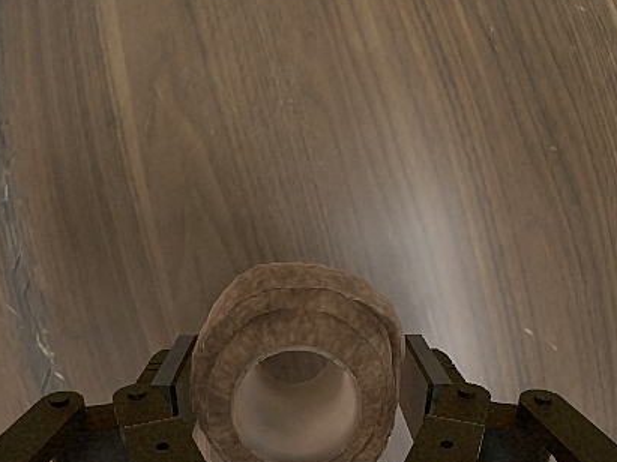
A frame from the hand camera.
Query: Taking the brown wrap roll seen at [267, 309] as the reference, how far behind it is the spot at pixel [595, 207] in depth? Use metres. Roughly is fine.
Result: Just about 0.10 meters.
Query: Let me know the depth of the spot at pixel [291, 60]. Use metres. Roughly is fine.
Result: Close to 0.22 meters.
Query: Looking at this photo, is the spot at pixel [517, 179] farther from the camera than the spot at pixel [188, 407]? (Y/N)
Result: Y
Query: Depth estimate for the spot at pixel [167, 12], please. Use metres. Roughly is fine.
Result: It's 0.22 meters away.
